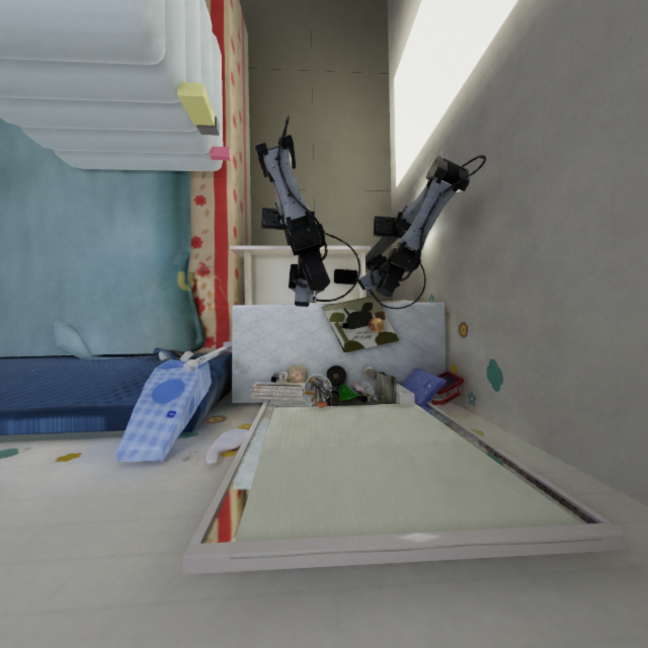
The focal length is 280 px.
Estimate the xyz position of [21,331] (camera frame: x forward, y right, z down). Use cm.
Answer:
(122.9, -133.0, 3.3)

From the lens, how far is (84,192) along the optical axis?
4.092ft

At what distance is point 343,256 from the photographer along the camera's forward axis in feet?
4.259

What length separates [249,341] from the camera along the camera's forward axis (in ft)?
3.708

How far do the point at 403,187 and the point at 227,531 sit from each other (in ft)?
5.852

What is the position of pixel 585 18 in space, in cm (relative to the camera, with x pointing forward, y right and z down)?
(57.9, 54.2, -63.2)

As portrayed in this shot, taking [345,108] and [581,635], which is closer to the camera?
[581,635]

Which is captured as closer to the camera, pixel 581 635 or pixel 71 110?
pixel 581 635

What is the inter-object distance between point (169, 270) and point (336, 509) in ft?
4.011

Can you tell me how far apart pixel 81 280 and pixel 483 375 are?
1.685m

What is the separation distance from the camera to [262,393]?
3.467ft

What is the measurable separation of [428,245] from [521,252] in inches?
23.71

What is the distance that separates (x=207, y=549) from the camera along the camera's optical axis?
367mm

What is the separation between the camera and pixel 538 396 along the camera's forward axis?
71.5 cm

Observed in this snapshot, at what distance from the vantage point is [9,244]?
1.228 meters

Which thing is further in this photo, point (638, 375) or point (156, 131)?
point (156, 131)

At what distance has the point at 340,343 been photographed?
3.715 feet
